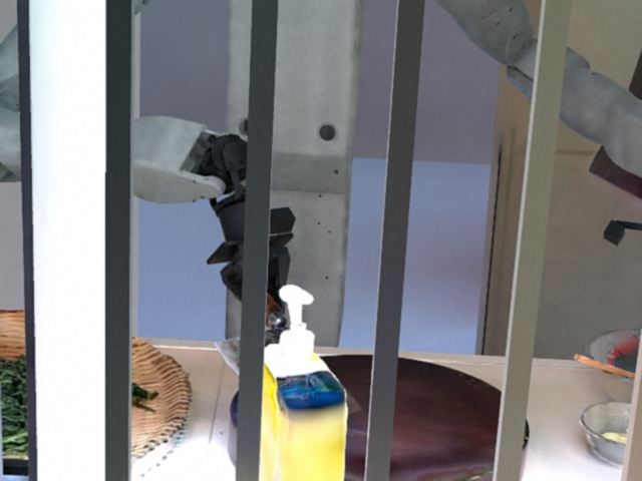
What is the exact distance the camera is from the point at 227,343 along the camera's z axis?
1.688 metres

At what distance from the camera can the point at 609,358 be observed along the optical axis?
1.944 metres

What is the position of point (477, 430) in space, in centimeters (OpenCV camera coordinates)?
(19.3, 23.3, 164.8)

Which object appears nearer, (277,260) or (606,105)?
(277,260)

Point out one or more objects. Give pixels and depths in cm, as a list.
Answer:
- chopstick (591, 363): 178.8 cm

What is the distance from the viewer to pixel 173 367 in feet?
6.013

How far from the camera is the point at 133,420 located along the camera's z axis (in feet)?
5.618

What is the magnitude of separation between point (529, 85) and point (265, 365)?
1.071 m

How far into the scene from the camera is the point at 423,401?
172.0cm

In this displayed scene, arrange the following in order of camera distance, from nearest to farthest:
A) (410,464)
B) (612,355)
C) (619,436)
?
(410,464), (619,436), (612,355)

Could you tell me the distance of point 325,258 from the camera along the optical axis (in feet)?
6.929

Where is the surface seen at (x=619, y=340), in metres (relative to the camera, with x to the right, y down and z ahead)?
(0.435, 0.146, 1.957)

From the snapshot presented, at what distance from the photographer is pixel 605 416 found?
1770 millimetres

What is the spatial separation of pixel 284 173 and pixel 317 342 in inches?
11.51

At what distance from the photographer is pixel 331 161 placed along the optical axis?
2.010 meters

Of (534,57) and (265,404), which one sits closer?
(265,404)

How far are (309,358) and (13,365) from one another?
0.583m

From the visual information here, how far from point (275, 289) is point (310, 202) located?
1.062ft
